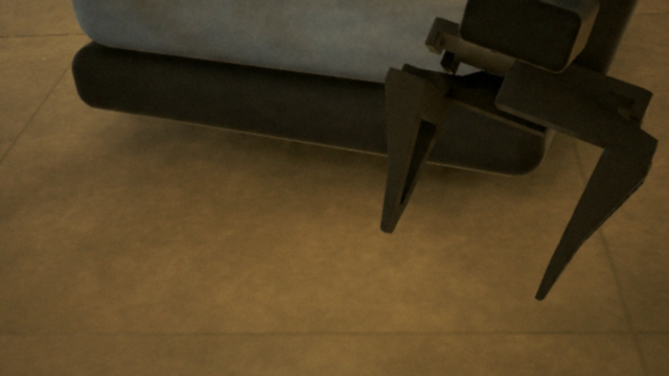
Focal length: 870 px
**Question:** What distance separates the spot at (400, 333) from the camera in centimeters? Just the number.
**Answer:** 65.9

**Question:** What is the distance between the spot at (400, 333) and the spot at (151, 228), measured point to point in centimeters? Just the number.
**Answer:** 26.8

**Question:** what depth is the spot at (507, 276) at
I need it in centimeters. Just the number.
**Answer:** 70.6

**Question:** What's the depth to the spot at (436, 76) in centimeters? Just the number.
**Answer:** 41.3

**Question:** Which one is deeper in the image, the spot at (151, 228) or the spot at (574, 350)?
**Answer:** spot at (151, 228)

